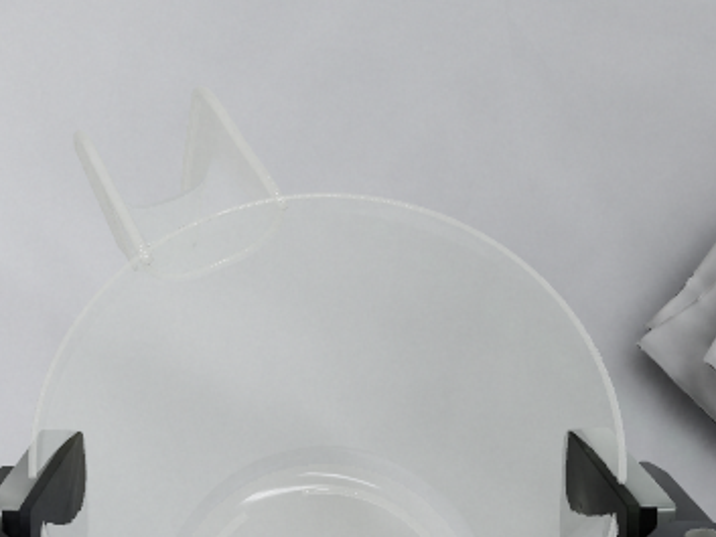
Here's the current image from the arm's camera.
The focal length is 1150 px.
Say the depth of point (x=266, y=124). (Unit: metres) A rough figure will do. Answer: Depth: 0.36 metres.
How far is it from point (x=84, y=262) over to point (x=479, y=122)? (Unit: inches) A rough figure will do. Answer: My estimate is 5 inches.
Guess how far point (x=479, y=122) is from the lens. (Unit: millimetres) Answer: Depth: 357 millimetres.
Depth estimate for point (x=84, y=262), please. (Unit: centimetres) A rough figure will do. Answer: Approximately 33 centimetres.
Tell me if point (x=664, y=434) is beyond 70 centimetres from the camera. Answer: No
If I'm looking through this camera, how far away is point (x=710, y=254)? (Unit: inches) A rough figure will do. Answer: 12 inches from the camera.
